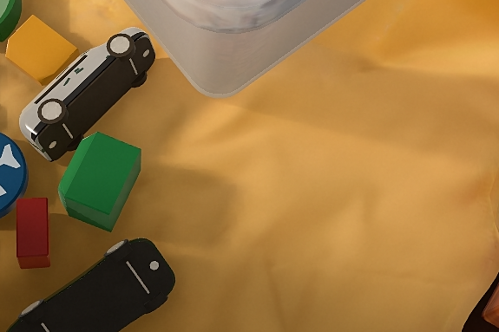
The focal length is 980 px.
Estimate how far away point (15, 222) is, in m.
0.411
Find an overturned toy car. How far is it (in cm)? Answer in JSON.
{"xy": [62, 329], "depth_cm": 38.5}
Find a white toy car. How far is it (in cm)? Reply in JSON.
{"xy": [135, 54], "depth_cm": 42.2}
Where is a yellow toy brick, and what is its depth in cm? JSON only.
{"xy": [28, 49], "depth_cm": 42.4}
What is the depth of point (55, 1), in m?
0.447
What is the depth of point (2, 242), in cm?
40.7
